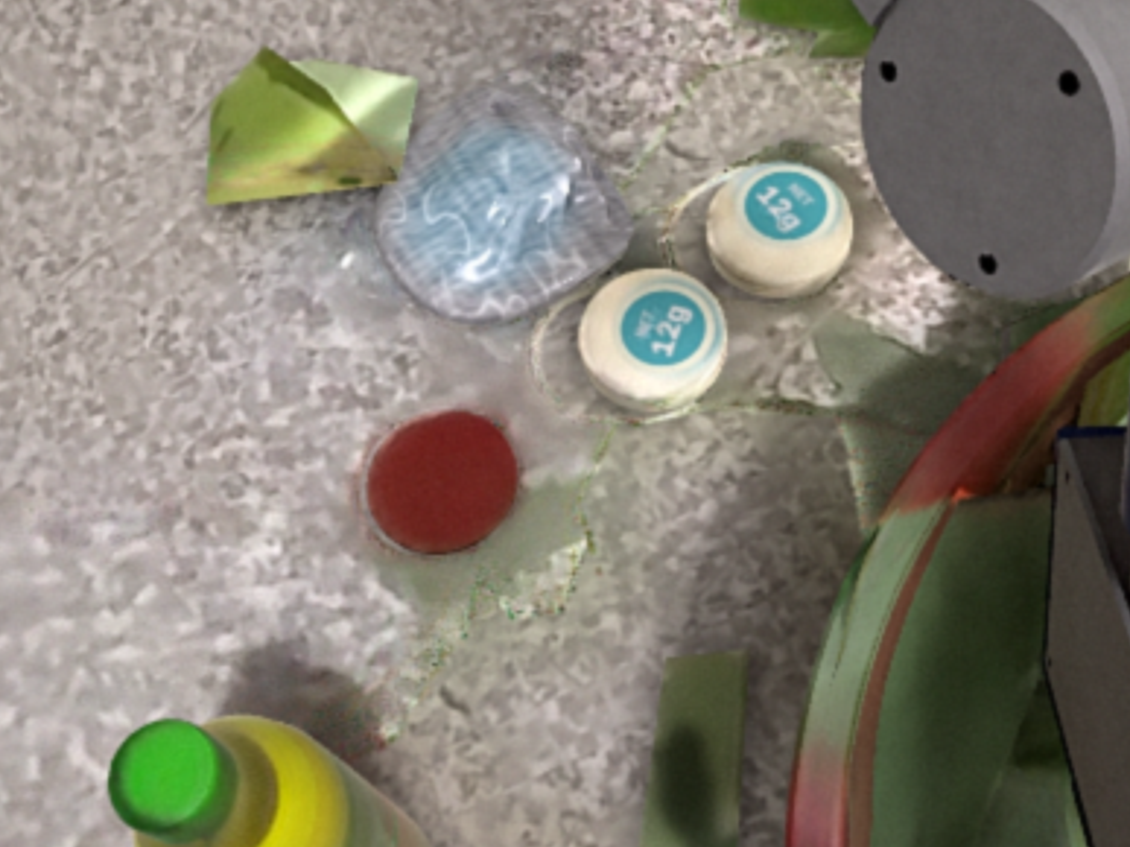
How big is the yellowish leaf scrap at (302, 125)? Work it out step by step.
Physical span ≈ 10.4 cm
Edge pixels: (210, 125), (408, 125)
Span in the image = 408 - 210 = 198 px
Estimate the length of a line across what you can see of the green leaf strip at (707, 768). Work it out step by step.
Physical span ≈ 3.8 cm
Edge pixels: (651, 760), (740, 773)
Span in the image = √((740 - 651)² + (773 - 760)²) = 90 px
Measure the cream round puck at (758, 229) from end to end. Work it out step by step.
Physical span ≈ 7.0 cm
Edge pixels: (706, 229), (851, 229)
Span in the image = 851 - 706 = 145 px
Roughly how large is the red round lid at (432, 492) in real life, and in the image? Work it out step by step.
Physical span ≈ 7.2 cm
Edge pixels: (388, 537), (496, 429)
Span in the image = √((496 - 388)² + (537 - 429)²) = 153 px
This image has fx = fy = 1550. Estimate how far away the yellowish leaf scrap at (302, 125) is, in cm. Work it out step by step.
Distance = focal length × physical span / span in the image = 1550 × 10.4 / 198 = 81.4 cm
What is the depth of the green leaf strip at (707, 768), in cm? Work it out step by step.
Distance = focal length × physical span / span in the image = 1550 × 3.8 / 90 = 65.4 cm
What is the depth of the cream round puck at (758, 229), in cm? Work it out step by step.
Distance = focal length × physical span / span in the image = 1550 × 7.0 / 145 = 74.8 cm
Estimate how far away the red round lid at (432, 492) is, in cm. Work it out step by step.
Distance = focal length × physical span / span in the image = 1550 × 7.2 / 153 = 72.9 cm
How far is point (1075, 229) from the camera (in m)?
0.234
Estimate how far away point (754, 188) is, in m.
0.758
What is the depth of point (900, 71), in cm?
25.2
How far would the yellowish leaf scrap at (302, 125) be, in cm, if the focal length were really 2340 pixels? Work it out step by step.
Distance = focal length × physical span / span in the image = 2340 × 10.4 / 198 = 122.9 cm
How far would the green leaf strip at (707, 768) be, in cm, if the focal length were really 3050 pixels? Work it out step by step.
Distance = focal length × physical span / span in the image = 3050 × 3.8 / 90 = 128.8 cm
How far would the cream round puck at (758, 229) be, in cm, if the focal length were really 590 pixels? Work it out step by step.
Distance = focal length × physical span / span in the image = 590 × 7.0 / 145 = 28.5 cm
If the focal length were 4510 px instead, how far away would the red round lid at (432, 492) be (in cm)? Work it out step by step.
Distance = focal length × physical span / span in the image = 4510 × 7.2 / 153 = 212.2 cm
